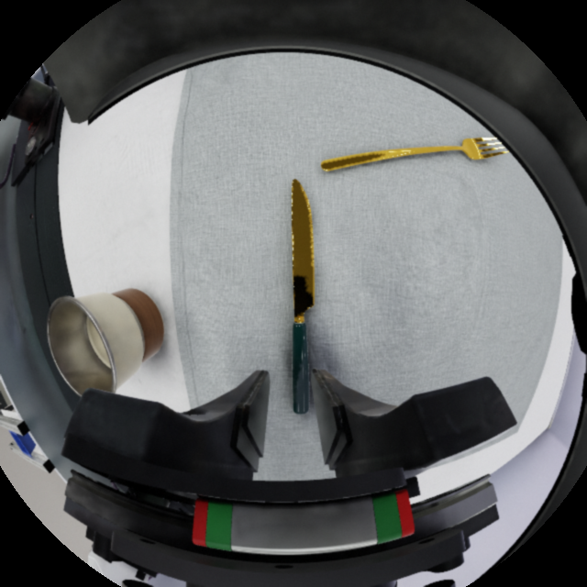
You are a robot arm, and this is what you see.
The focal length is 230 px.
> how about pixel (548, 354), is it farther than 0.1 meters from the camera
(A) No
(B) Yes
B
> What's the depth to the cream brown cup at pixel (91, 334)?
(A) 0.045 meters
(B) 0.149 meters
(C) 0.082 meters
B
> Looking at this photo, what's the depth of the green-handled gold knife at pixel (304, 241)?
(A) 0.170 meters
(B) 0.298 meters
A
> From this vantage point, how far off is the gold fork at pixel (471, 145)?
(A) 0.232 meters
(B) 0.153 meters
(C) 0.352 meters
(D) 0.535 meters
B
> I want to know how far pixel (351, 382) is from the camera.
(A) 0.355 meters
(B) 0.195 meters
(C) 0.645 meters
B
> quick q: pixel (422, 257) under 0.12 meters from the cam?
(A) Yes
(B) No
B
